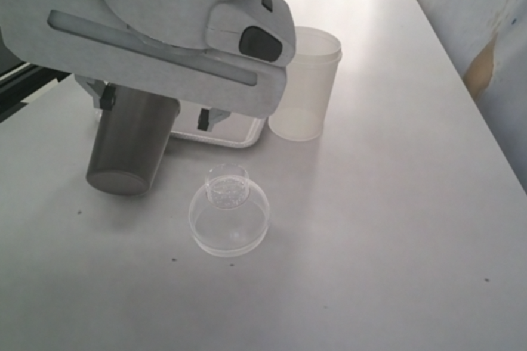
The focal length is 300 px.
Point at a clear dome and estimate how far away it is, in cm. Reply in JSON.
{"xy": [221, 225], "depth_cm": 28.3}
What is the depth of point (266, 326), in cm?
26.8
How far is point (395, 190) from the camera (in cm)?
40.8
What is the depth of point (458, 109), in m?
0.58
